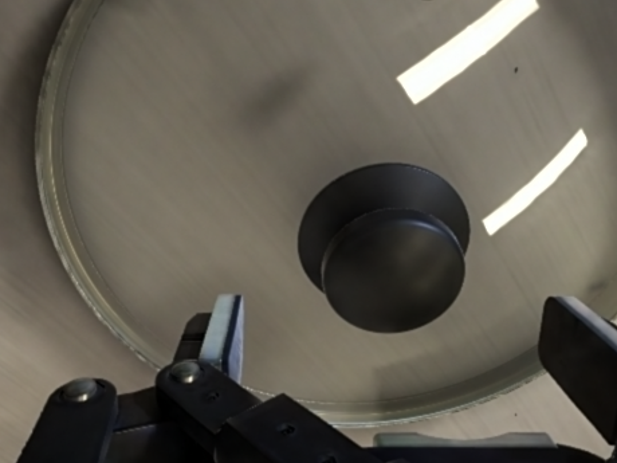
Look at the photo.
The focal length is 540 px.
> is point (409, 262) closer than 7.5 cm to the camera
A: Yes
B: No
B
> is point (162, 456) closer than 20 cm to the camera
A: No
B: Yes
B
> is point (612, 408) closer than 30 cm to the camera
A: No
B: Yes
B
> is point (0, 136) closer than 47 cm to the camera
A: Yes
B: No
A
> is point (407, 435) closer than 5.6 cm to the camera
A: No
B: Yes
A
